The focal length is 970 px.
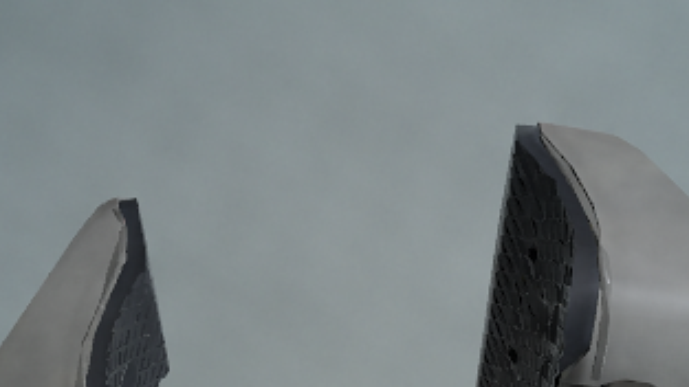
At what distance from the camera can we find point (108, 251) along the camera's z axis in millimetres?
115

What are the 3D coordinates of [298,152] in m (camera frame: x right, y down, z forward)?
(-0.036, -0.031, 0.753)

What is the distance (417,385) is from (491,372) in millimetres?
710

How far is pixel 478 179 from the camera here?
2.502ft

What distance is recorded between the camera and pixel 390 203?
0.768 metres

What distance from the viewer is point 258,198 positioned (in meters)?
0.765

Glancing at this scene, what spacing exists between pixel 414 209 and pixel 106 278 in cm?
66.3

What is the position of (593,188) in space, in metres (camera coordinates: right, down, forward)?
(0.024, 0.000, 0.096)

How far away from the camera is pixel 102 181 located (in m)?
0.758

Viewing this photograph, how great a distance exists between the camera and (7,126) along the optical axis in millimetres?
743

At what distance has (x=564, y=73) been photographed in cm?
73.7

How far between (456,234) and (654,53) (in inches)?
7.84

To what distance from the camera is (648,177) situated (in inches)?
3.83

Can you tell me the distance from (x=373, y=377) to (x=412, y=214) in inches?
5.92

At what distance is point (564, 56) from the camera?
28.85 inches

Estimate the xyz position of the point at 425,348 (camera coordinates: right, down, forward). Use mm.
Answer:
(68, 131, 809)
